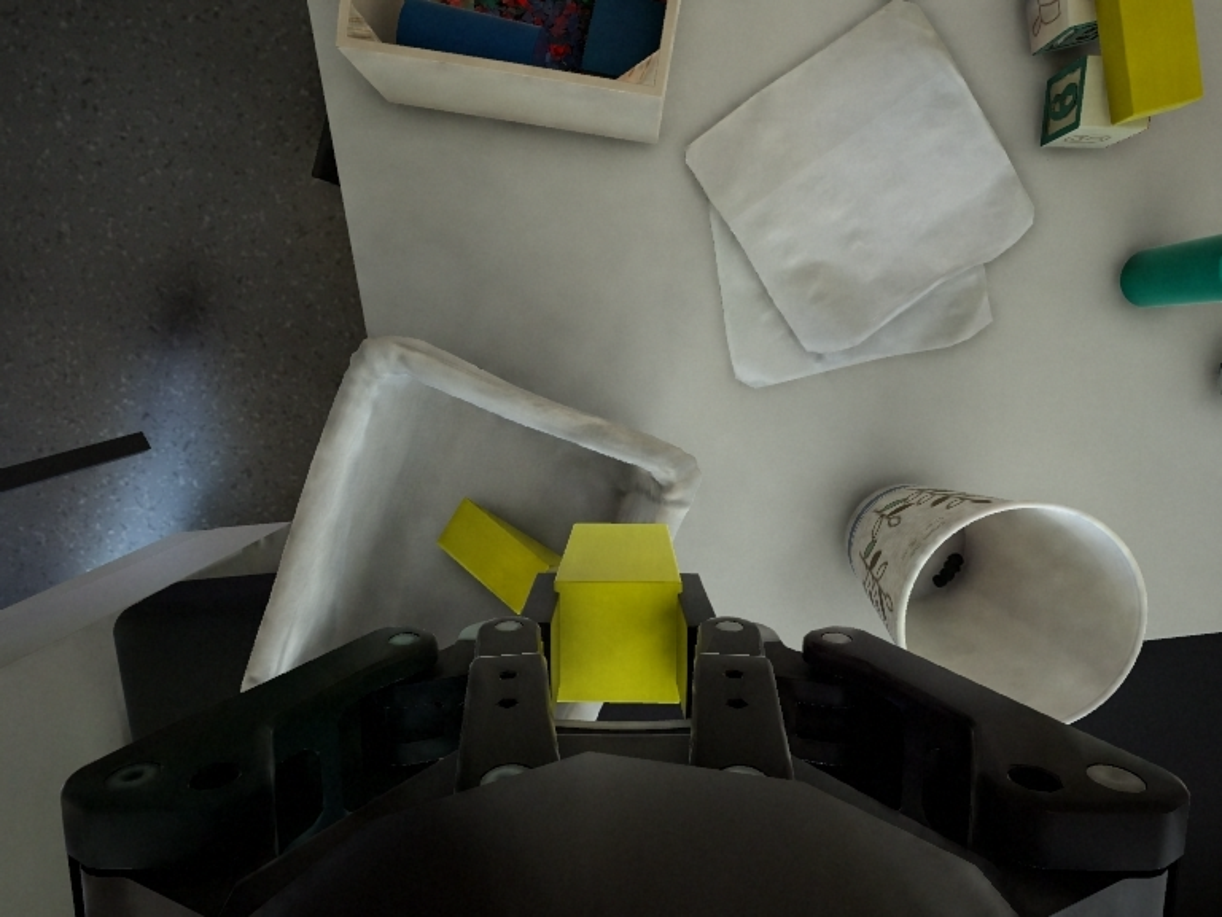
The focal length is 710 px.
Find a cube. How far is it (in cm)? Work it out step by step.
Pixel: (1079, 88)
Edges: (1095, 54), (1095, 148)
Size in pixels = 148 − 54 = 94 px
True size ≈ 4.3 cm
Depth = focal length × true size / size in pixels = 710 × 4.3 / 94 = 32.5 cm
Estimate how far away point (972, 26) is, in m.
0.331
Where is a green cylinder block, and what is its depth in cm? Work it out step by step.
Pixel: (1175, 284)
Edges: (1169, 243), (1174, 305)
Size in pixels = √((1174 − 1169)² + (305 − 243)²) = 62 px
True size ≈ 2.8 cm
Depth = focal length × true size / size in pixels = 710 × 2.8 / 62 = 32.1 cm
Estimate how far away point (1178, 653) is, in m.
0.640
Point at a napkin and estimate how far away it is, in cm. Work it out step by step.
Pixel: (906, 212)
Edges: (746, 254), (979, 106)
Size in pixels = √((979 − 746)² + (254 − 106)²) = 276 px
True size ≈ 12.5 cm
Depth = focal length × true size / size in pixels = 710 × 12.5 / 276 = 32.2 cm
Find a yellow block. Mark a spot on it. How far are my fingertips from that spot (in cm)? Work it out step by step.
Where the fingertips would meet: at (617, 613), depth ≈ 18.1 cm
Yellow block: at (613, 583), depth ≈ 16.2 cm
Forward = object depth − fingertip depth = 16.2 − 18.1 = -1.9 cm
Right of the fingertips ≈ -0.1 cm
Down from the fingertips ≈ -1.1 cm
Straight-line distance = √(forward² + right² + down²) = √((-1.9)² + (-0.1)² + (-1.1)²) = 2.2 cm
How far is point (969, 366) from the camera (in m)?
0.355
